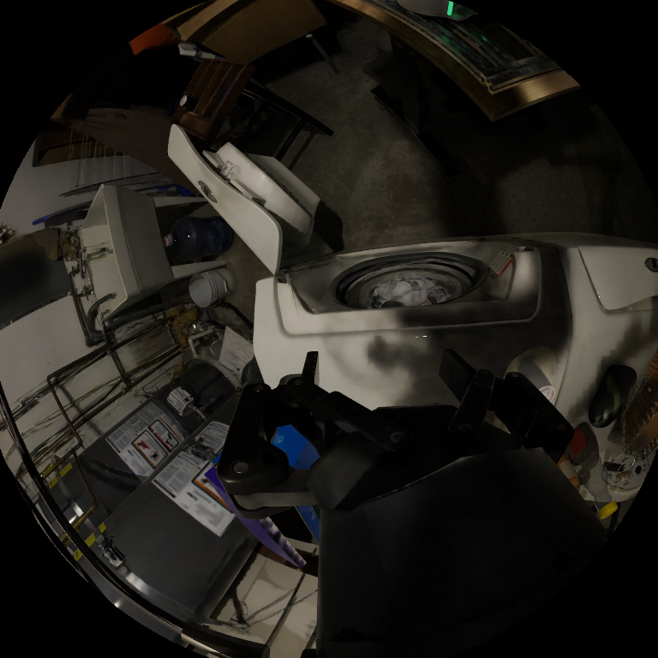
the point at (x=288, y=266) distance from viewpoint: 22.7 in
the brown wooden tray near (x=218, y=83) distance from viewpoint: 18.2 in
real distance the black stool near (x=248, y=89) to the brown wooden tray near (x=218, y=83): 4.8 in
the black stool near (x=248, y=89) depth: 20.3 in
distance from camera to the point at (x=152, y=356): 52.2 in
